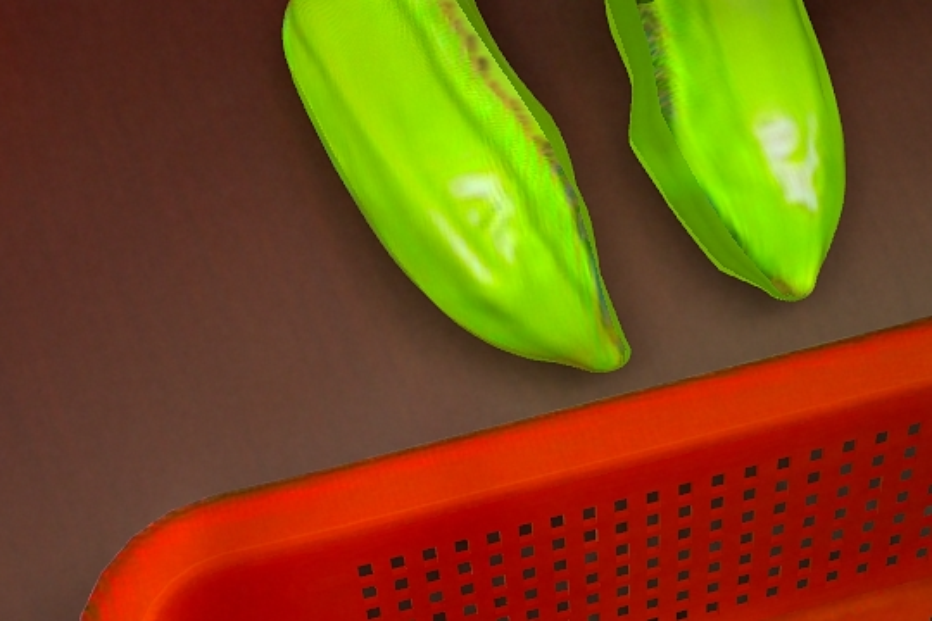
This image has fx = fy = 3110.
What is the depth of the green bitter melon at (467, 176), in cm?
79.6
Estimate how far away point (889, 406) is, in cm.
69.2
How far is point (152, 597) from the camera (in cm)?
67.8
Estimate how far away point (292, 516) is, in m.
0.682
